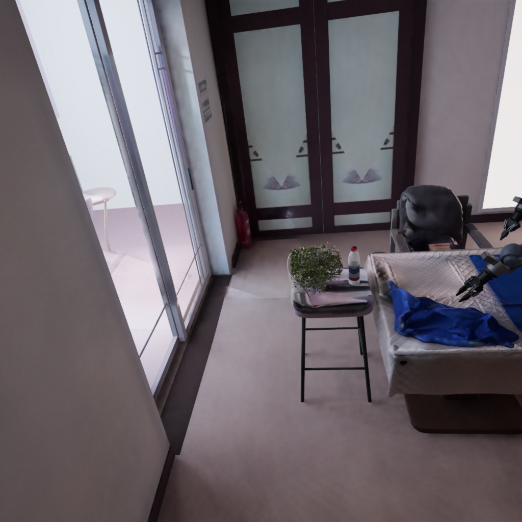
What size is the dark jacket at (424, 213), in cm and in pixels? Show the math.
Actual size ≈ 42.5 cm
Opposite edges: (399, 213), (462, 213)
Size in pixels = 462 - 399 = 63 px
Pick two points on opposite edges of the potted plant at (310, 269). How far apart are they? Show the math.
Actual size ≈ 27.4 cm
Opposite edges: (291, 271), (342, 266)
Size in pixels = √((342 - 291)² + (271 - 266)²) = 51 px
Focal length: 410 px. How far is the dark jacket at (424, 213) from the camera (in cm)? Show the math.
Depth = focal length · actual size / size in pixels = 410 · 42.5 / 63 = 276.6 cm
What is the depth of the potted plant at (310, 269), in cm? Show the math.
Depth = focal length · actual size / size in pixels = 410 · 27.4 / 51 = 220.3 cm
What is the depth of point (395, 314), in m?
2.023
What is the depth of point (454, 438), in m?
2.216
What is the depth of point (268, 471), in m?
2.167
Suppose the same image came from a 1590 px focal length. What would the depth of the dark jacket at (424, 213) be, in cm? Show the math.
Depth = focal length · actual size / size in pixels = 1590 · 42.5 / 63 = 1072.6 cm
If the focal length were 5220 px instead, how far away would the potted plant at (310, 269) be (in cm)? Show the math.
Depth = focal length · actual size / size in pixels = 5220 · 27.4 / 51 = 2804.5 cm
